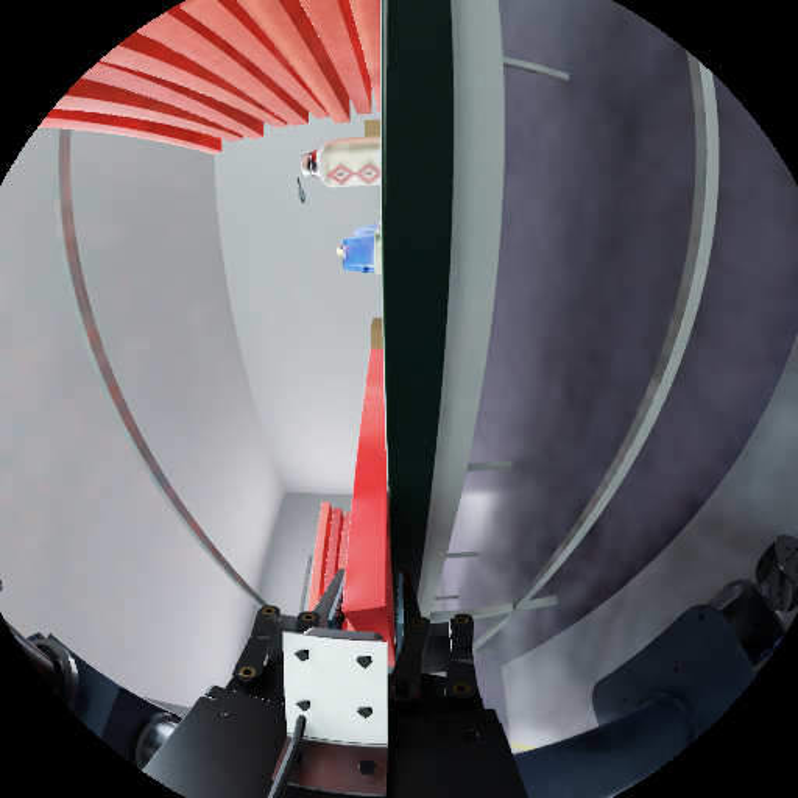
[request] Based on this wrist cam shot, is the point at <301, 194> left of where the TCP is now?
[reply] yes
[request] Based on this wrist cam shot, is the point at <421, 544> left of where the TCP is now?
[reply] no
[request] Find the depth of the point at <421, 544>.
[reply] 23.3cm
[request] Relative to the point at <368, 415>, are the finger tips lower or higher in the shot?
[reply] lower
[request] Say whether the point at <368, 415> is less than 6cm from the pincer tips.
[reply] no
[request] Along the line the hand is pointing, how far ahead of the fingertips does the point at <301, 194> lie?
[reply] 10.7cm
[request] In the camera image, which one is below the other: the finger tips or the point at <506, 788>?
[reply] the point at <506, 788>
